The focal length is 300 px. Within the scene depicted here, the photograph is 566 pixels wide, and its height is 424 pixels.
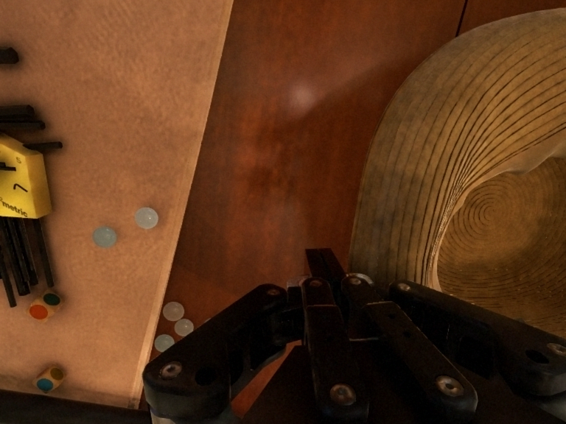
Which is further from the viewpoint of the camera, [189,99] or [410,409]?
[189,99]

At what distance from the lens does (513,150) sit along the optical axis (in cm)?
16.1

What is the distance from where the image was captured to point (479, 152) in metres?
0.152

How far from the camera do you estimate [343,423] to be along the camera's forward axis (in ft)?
0.208

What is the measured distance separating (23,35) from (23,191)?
0.111 m

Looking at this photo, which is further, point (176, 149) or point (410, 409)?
point (176, 149)

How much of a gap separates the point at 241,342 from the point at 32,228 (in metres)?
0.251

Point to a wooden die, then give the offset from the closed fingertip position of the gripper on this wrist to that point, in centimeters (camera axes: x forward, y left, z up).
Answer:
[49, 383], offset (10.7, 23.7, -12.9)

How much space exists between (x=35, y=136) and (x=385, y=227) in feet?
0.869

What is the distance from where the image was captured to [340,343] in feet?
0.275

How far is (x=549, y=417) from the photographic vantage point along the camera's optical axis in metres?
0.071

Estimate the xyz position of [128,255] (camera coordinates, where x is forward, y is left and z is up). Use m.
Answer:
(0.264, 0.136, -0.038)

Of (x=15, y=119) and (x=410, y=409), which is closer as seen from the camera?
(x=410, y=409)

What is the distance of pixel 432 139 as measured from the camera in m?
0.137

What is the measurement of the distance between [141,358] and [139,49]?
27.7cm

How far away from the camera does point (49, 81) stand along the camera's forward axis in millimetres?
221

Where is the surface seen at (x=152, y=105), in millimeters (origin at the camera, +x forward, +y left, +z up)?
(231, 100, 82)

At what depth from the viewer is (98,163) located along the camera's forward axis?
0.788ft

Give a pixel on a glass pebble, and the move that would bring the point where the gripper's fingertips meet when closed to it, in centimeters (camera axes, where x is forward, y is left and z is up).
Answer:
(103,233), offset (7.5, 16.7, 1.2)
